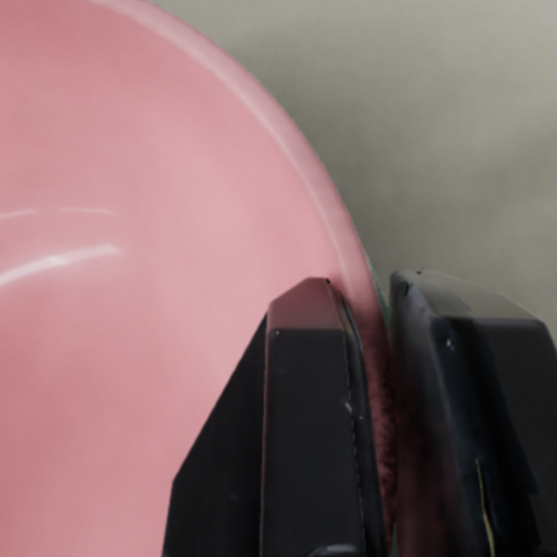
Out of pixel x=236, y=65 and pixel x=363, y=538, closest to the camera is pixel x=363, y=538.
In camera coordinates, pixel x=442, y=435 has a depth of 6.5 cm.
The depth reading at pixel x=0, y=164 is 14.8 cm.
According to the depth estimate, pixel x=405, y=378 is 8.4 cm from the camera.
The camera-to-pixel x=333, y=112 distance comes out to 20.7 cm.
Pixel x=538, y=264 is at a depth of 18.5 cm.
